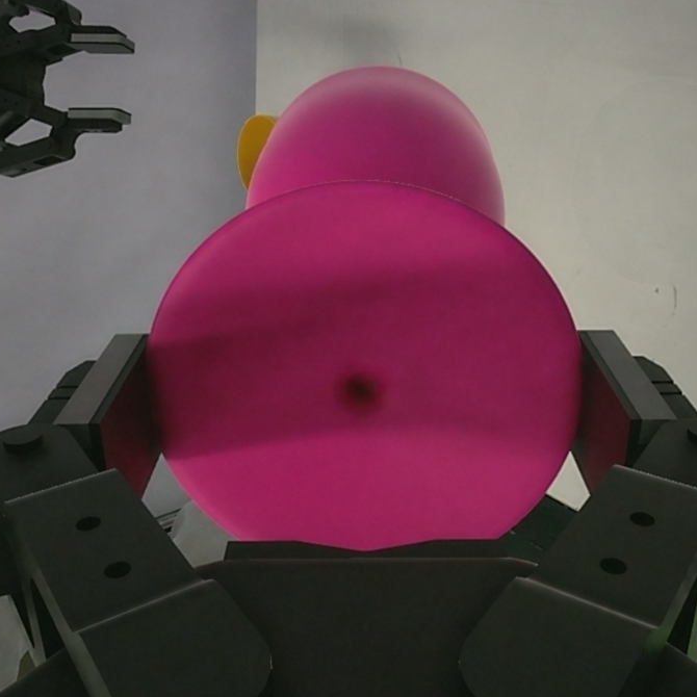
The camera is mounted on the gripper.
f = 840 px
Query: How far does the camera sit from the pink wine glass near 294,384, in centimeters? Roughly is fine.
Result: 15 cm
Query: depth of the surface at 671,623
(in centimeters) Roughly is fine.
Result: 8 cm
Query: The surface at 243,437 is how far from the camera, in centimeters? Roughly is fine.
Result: 15 cm
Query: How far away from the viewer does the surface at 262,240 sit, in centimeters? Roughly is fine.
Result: 13 cm
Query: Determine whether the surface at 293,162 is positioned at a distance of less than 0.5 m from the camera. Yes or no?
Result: Yes
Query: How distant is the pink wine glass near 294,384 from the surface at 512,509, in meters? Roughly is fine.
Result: 0.05 m
